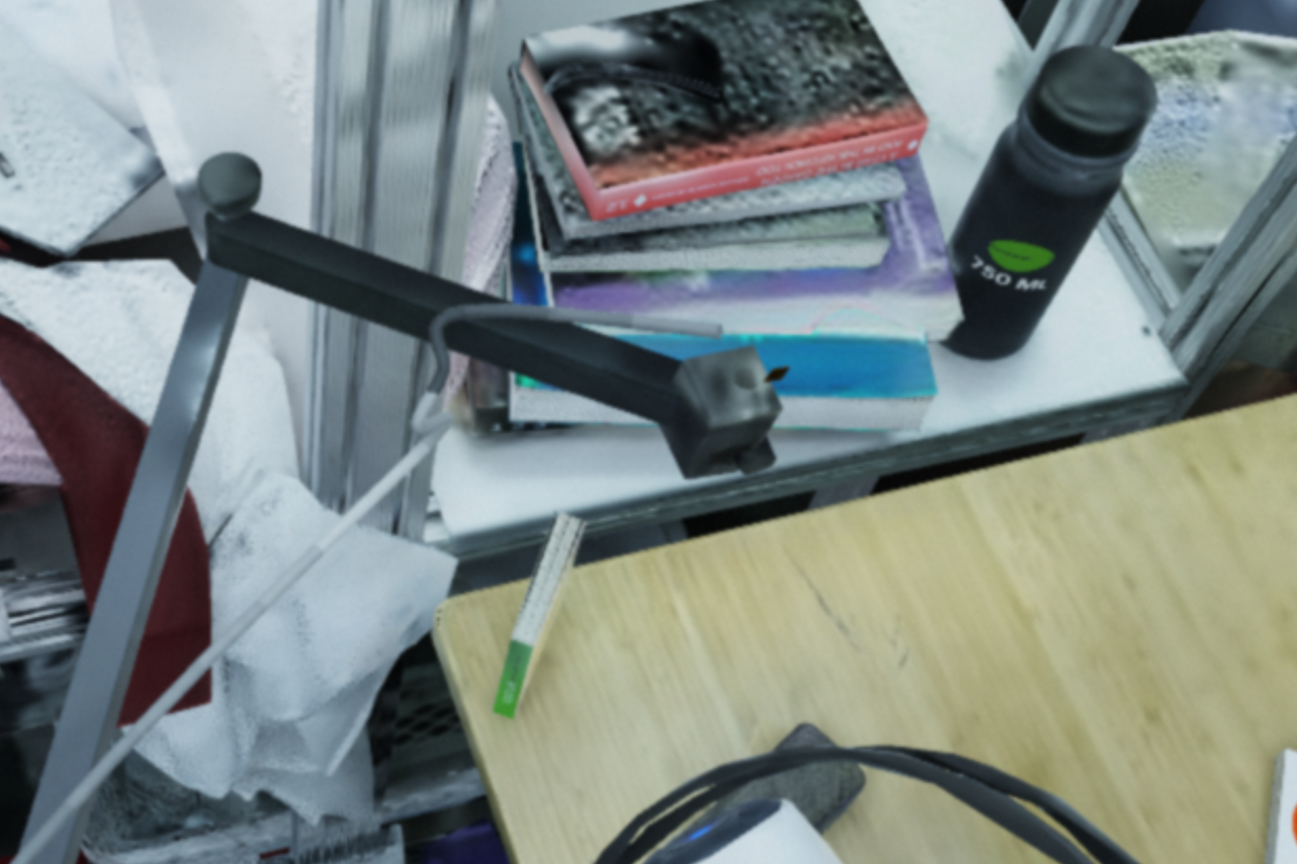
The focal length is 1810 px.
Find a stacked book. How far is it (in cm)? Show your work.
Position in the image: (791, 124)
Opposite edges: (548, 130), (892, 61)
Size in the image = sqrt((892 - 548)**2 + (130 - 61)**2) = 351 px
Actual size ~ 23.9 cm
Depth = focal length * actual size / size in the image = 1810 * 23.9 / 351 = 123.2 cm
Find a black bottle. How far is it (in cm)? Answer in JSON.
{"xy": [1086, 137], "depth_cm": 110.3}
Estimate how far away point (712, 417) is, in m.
0.760
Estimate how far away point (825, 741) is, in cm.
104.8
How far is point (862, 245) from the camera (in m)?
1.193
